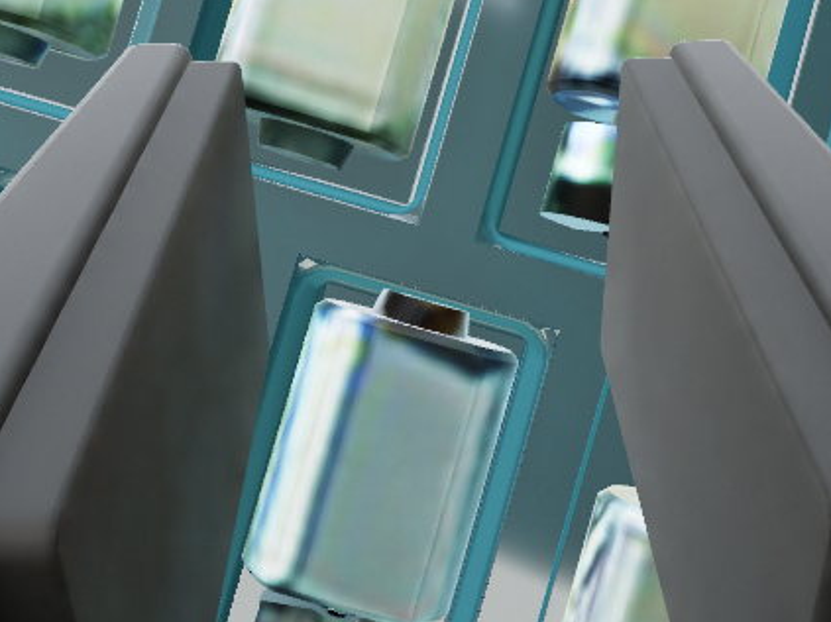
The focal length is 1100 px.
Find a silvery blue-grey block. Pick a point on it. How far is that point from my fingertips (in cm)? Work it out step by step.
Where the fingertips would meet: pixel (434, 212), depth: about 7.4 cm
Silvery blue-grey block: pixel (319, 534), depth: about 9.6 cm
Forward = object depth - fingertip depth = 9.6 - 7.4 = 2.2 cm
Right of the fingertips: about -1.1 cm
Down from the fingertips: about 2.8 cm
Straight-line distance = sqrt(forward^2 + right^2 + down^2) = sqrt(2.2^2 + (-1.1)^2 + 2.8^2) = 3.7 cm
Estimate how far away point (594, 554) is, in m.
0.10
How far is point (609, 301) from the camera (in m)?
0.07
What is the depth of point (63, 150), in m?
0.05
